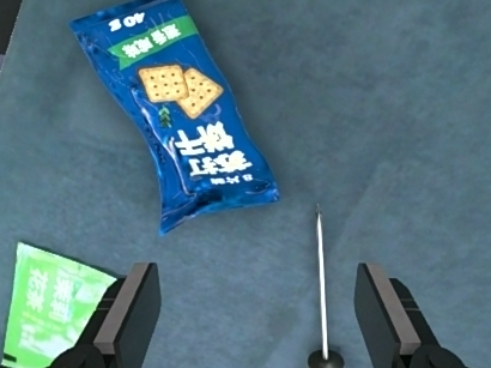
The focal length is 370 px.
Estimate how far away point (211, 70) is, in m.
0.179
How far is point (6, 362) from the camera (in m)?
0.263
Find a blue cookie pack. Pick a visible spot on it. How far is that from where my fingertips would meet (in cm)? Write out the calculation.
Where the fingertips would meet: at (257, 282), depth ≈ 13.6 cm
Blue cookie pack: at (157, 83), depth ≈ 17.4 cm
Forward = object depth − fingertip depth = 17.4 − 13.6 = 3.8 cm
Right of the fingertips ≈ -4.7 cm
Down from the fingertips ≈ -8.1 cm
Distance = √(forward² + right² + down²) = √(3.8² + (-4.7)² + (-8.1)²) = 10.1 cm
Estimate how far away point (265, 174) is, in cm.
19.3
